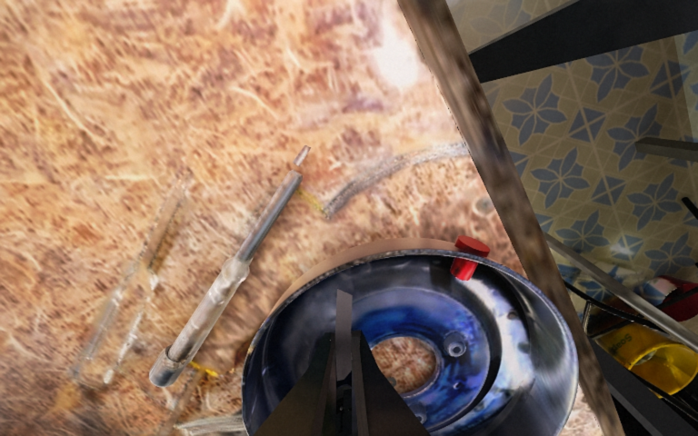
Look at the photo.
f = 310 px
Question: distance camera the long grey bar seen at column 556, row 246
(in millimetres)
Answer: 1109mm

Question: How far off is the clear handled screwdriver seen at column 209, row 310 from whoever took this picture in millimetres?
Answer: 139mm

Question: what is distance of pixel column 282, row 361 to the camera
(in millimetres)
Answer: 162mm

Question: Please verify whether the lens is less than 500mm from pixel column 553, row 27. Write 1 for yes and 0 for no.
Answer: 1

Question: Check whether pixel column 373, row 405 lies at a greater depth than pixel column 433, row 404. Write 1 for yes and 0 for no.
Answer: 0

Question: Depth to pixel column 412, row 430, please. (in millimetres)
Answer: 85mm

